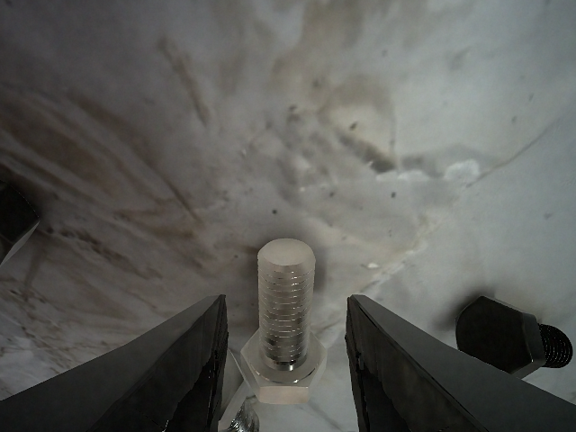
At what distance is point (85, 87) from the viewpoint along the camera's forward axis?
68mm

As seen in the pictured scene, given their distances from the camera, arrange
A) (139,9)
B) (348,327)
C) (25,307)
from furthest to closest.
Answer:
(25,307), (348,327), (139,9)

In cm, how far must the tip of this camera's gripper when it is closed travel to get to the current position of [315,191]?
3.4

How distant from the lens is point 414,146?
76 millimetres

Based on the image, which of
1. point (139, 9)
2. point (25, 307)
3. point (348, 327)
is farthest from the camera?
point (25, 307)

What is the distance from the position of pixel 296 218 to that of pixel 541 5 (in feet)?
0.217

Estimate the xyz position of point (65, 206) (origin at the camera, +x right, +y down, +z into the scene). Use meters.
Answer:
(-0.059, -0.002, 0.085)

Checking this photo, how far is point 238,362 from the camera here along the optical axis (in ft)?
0.417

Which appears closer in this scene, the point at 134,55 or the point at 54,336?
the point at 134,55

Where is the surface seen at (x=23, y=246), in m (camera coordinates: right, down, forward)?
(-0.076, 0.009, 0.093)

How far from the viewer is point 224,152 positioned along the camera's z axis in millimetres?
77

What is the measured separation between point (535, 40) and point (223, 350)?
3.70 inches

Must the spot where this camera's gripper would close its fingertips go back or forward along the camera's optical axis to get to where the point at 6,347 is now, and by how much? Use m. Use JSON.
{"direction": "forward", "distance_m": 0.038}

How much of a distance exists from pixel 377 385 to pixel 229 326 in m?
0.060

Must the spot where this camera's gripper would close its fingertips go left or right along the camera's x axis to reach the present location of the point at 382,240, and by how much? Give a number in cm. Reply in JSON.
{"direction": "right", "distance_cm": 2.7}

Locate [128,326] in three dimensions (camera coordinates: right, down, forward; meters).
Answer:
(-0.056, 0.039, 0.114)

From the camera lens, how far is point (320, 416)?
15.3 centimetres

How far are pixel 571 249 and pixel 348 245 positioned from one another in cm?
6.6

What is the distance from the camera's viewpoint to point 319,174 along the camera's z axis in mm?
80

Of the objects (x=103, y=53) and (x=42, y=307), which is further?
(x=42, y=307)

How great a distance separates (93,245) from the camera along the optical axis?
9.3 cm

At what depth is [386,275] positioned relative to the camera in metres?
0.100

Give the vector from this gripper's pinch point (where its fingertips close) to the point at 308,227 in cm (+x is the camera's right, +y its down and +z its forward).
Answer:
(0.6, -2.3, 0.6)

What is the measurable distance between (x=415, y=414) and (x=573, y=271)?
9.3 centimetres

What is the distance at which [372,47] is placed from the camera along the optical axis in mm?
64

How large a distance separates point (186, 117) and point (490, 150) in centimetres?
7.1

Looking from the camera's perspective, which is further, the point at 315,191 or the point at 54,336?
the point at 54,336
